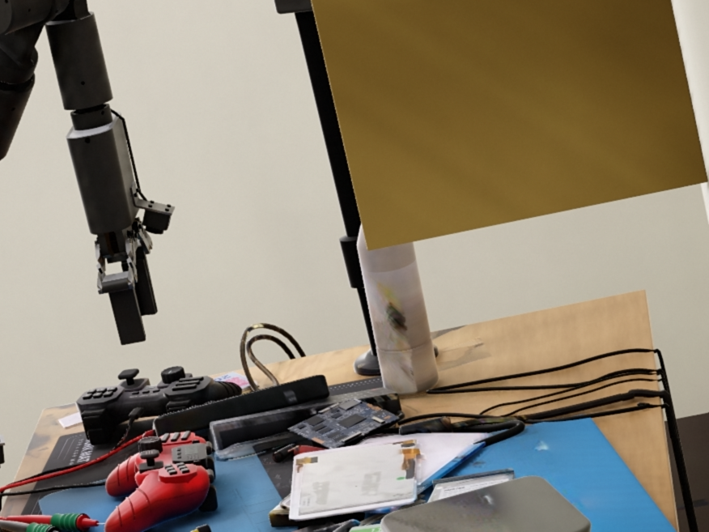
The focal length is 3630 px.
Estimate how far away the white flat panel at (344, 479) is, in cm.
319.8
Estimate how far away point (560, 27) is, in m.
2.274
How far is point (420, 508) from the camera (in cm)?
267.0
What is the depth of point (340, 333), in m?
5.362
